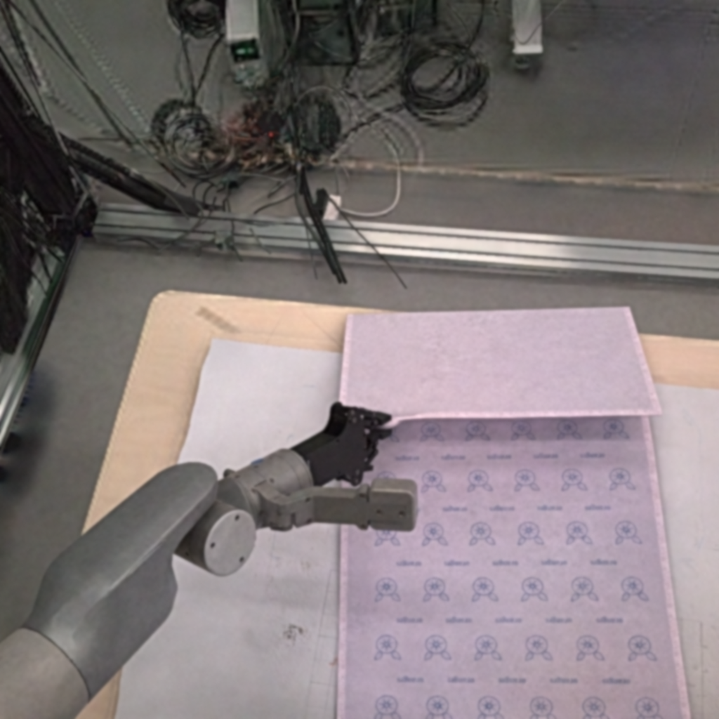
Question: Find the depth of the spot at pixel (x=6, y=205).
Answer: 173 cm

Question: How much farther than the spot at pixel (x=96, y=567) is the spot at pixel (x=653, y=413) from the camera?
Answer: 28 cm

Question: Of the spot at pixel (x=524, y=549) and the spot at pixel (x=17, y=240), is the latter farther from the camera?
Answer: yes

